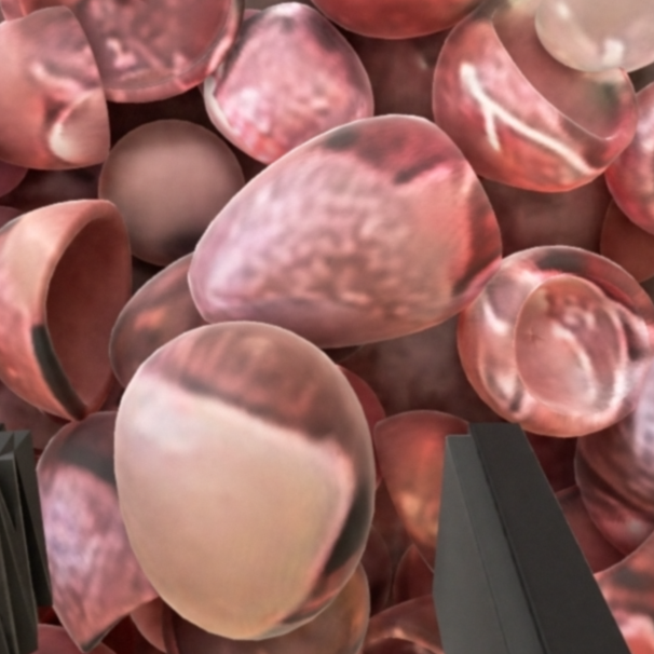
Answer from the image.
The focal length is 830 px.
1. How much more distant than the spot at (10, 465) is the spot at (154, 58)? A rough figure will do.
2 inches
2. How much more distant than the spot at (166, 513) is the spot at (485, 298)? A rough figure will do.
1 inch
3. How much more distant than the spot at (517, 605) is the spot at (412, 430)? A rough figure will do.
3 inches
